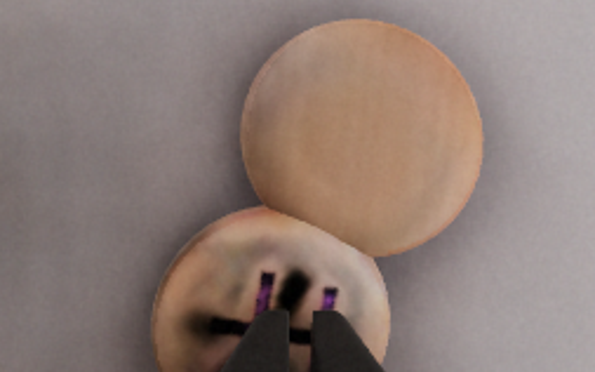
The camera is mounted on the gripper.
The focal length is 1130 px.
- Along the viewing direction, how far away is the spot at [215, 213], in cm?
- ~13.5 centimetres
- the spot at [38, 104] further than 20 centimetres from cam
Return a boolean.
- False
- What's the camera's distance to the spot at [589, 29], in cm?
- ~13.6 centimetres
